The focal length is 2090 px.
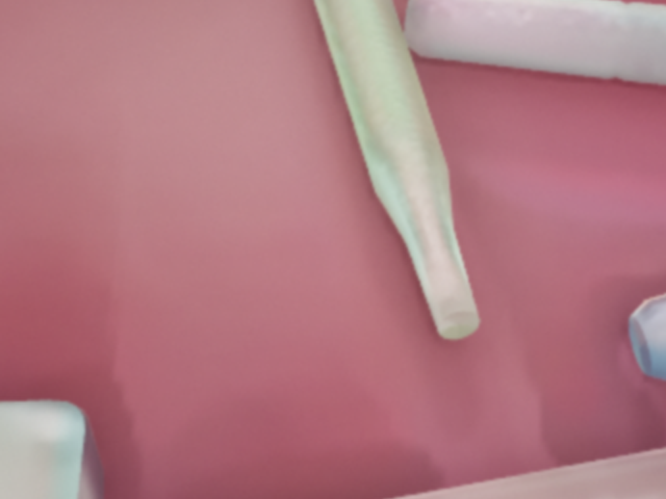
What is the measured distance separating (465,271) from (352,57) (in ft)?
0.138

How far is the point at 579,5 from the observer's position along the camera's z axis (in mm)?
307

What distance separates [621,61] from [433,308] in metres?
0.053

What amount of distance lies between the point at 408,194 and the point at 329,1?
42 millimetres

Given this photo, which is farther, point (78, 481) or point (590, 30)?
point (590, 30)

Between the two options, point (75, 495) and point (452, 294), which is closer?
point (75, 495)

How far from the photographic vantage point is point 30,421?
0.858 ft

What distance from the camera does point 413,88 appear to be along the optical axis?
0.989 feet

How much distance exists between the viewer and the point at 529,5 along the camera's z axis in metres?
0.308

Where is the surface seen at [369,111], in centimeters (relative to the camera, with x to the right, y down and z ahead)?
(0.5, -2.0, 29.9)

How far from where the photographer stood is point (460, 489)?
25.4cm

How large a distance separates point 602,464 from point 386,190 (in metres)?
0.056

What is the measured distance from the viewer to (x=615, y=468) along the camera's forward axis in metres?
0.254

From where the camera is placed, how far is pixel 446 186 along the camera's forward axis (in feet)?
0.956

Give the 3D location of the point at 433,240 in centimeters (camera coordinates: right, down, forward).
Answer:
(1.4, -0.1, 28.3)

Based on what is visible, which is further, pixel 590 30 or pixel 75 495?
pixel 590 30

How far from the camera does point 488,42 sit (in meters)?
0.309
